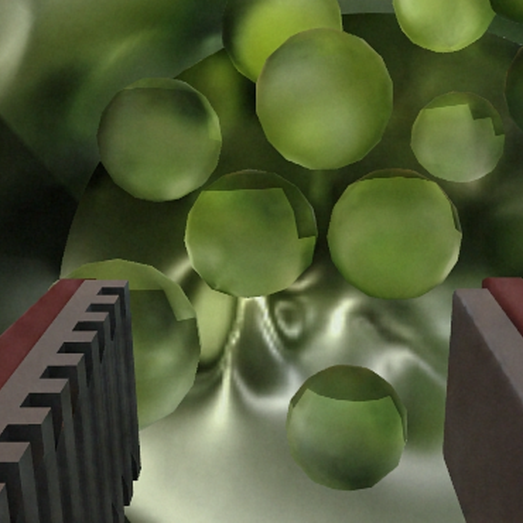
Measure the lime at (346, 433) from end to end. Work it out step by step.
Actual size ~ 2.1 cm
Opposite edges: (346, 364), (346, 490)
Size in pixels = 490 - 364 = 126 px
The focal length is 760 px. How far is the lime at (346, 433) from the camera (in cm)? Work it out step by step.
Distance = focal length * actual size / size in pixels = 760 * 2.1 / 126 = 12.7 cm
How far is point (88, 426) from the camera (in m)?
0.056
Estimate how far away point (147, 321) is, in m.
0.119
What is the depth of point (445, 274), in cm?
13.7
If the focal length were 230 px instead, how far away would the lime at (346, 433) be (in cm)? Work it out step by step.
Distance = focal length * actual size / size in pixels = 230 * 2.1 / 126 = 3.8 cm
